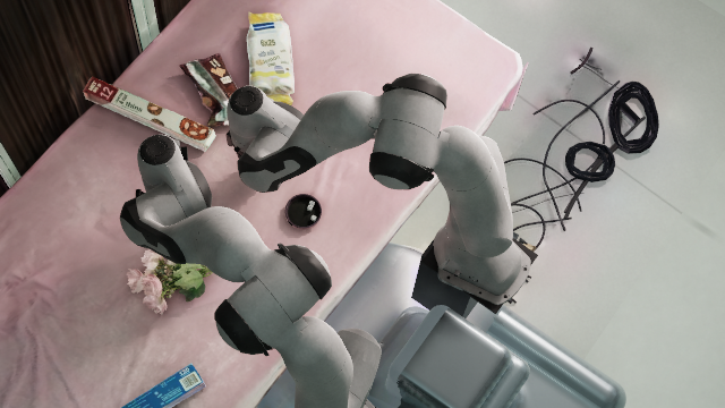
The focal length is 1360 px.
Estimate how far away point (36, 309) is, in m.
2.979
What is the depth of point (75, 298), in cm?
299.0
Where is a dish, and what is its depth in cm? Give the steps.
Location: (298, 221)
Edge pixels: (285, 211), (321, 211)
Apparent size = 321 - 285 = 36 px
Real size ≈ 8.2 cm
Distance = focal length · real size / apparent size = 1360 · 8.2 / 36 = 309.8 cm
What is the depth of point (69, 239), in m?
3.036
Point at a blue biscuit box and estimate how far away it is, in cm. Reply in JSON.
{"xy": [171, 393], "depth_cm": 287.9}
